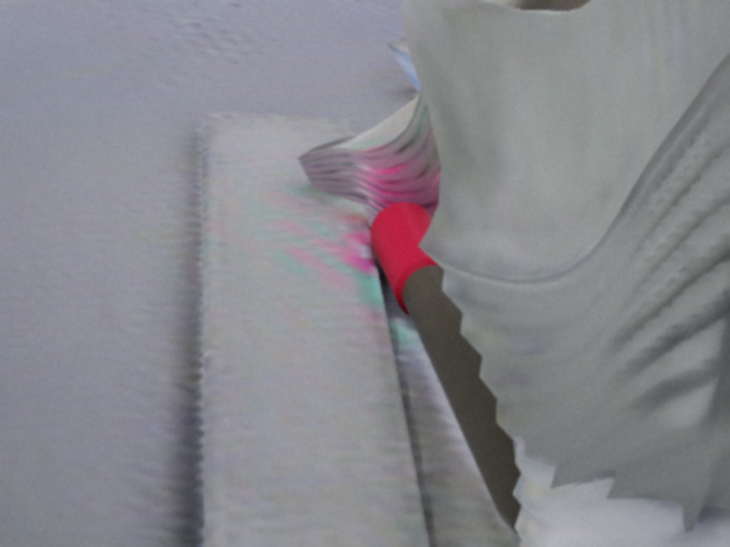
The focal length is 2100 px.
Roughly how far is the point at [579, 482] from the point at [630, 121] in the actual scene (inches)?

2.2

Depth reading at the point at [404, 242] (inches)?

16.7

Determine the distance from the point at [404, 242] to the point at [362, 210]. (in inches)

1.5

Estimate the camera's range to the point at [579, 482]. (in inches)

12.6

Estimate the camera's range to the point at [669, 77]. (in inches)

12.4

is the camera less than 30 inches away from the point at [556, 191]
(yes/no)

yes

